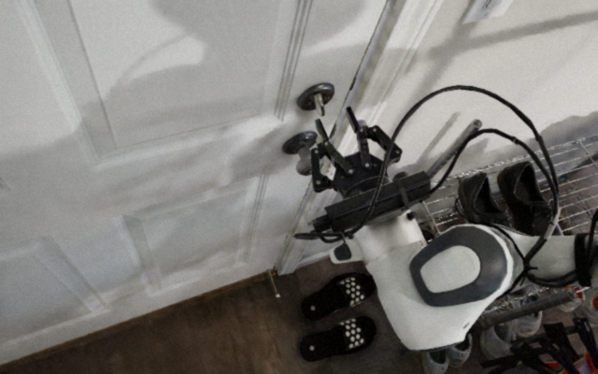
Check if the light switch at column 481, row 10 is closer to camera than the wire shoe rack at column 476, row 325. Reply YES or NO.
YES

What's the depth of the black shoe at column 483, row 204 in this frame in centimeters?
About 125.5 centimeters

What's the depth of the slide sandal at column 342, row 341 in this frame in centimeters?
About 163.7 centimeters

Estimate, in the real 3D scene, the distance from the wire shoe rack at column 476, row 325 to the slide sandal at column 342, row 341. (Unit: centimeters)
About 56.2 centimeters

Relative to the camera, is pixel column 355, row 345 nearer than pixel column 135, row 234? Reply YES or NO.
NO

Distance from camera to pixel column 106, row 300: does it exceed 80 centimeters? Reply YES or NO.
YES

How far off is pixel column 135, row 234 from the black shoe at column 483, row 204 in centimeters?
About 85.5 centimeters

